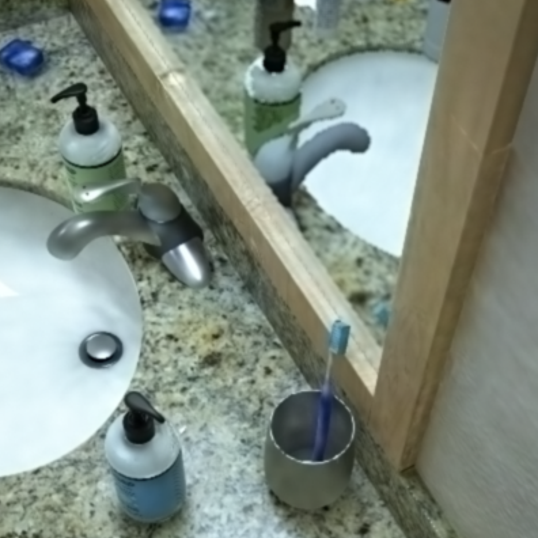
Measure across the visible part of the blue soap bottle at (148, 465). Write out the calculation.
True size ≈ 6.6 cm
Endpoints: (110, 471), (183, 461)
Apparent size = √((183 - 110)² + (471 - 461)²) = 74 px
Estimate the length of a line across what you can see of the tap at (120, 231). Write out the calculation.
True size ≈ 16.2 cm
Endpoints: (65, 220), (205, 249)
Apparent size = √((205 - 65)² + (249 - 220)²) = 143 px
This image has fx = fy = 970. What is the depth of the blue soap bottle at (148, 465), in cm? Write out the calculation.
Depth = focal length × true size / apparent size = 970 × 6.6 / 74 = 86.5 cm
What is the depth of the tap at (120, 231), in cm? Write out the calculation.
Depth = focal length × true size / apparent size = 970 × 16.2 / 143 = 109.9 cm
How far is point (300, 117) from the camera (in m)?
0.83
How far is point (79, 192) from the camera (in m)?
1.02
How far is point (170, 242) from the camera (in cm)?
110.8
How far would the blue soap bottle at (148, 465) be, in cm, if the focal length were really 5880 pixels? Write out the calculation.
Depth = focal length × true size / apparent size = 5880 × 6.6 / 74 = 524.4 cm
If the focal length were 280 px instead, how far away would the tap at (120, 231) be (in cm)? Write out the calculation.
Depth = focal length × true size / apparent size = 280 × 16.2 / 143 = 31.7 cm
